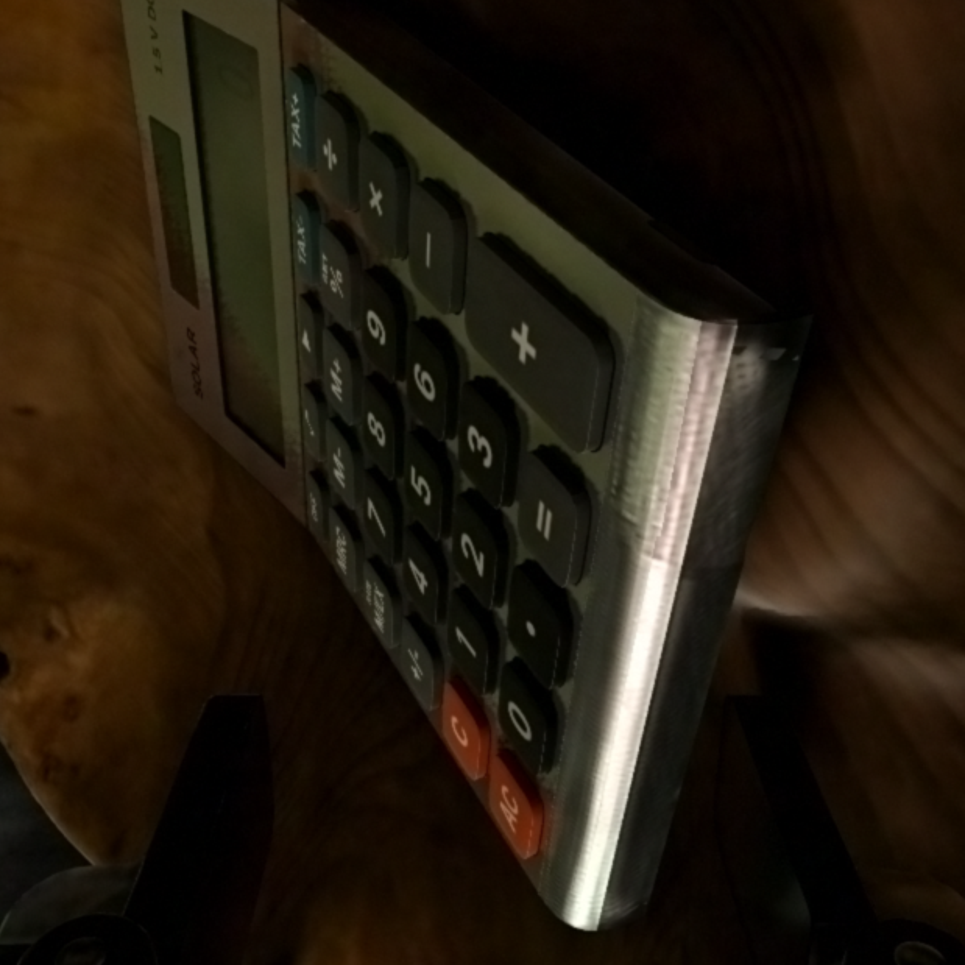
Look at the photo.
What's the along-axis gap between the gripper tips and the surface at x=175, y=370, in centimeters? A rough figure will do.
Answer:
10 centimeters.
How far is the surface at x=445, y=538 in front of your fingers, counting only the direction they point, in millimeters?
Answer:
14 millimeters.
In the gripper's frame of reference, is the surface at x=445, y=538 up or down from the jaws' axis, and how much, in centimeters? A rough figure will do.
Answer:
2 centimeters up.
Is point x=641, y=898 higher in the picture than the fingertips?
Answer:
No.
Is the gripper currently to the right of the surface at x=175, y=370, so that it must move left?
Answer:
Yes.
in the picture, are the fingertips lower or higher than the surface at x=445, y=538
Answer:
Lower.
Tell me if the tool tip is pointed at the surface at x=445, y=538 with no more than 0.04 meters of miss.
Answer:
Yes.
